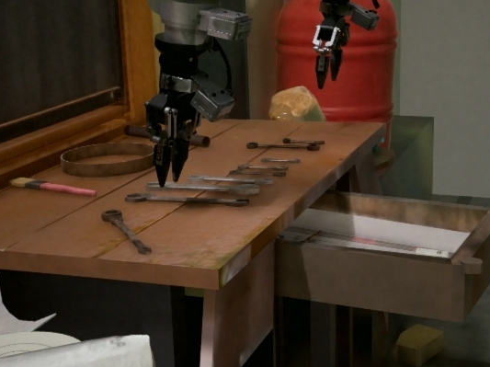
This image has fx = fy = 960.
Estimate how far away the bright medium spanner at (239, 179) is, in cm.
152.5
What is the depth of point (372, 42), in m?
2.255
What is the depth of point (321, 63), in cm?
170.5
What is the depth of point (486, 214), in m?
1.441
